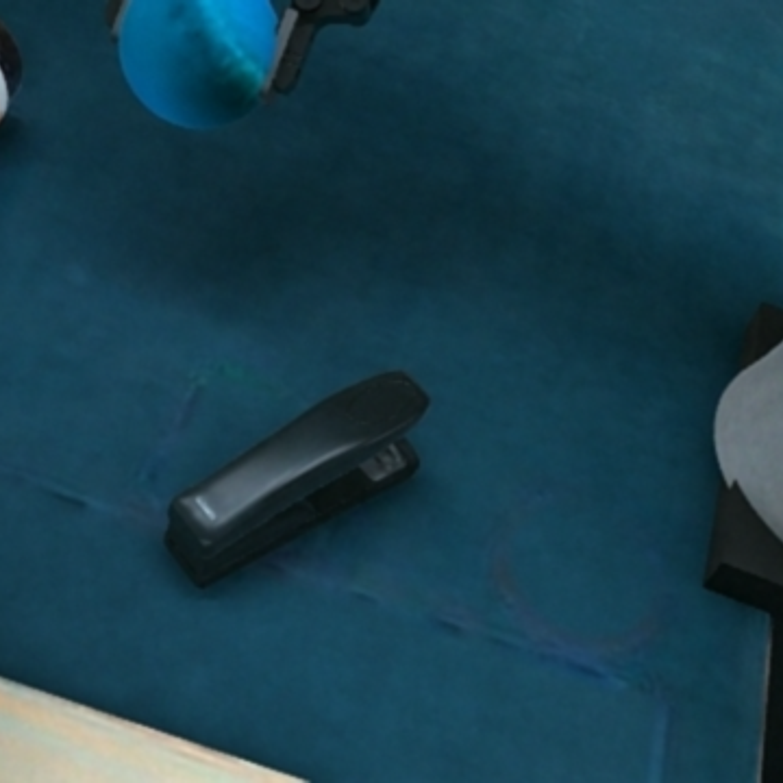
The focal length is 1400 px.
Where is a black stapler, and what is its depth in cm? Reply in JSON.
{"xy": [279, 481], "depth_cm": 54.7}
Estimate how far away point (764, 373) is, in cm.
63.8
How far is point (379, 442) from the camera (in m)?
0.56
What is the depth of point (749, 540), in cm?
61.2
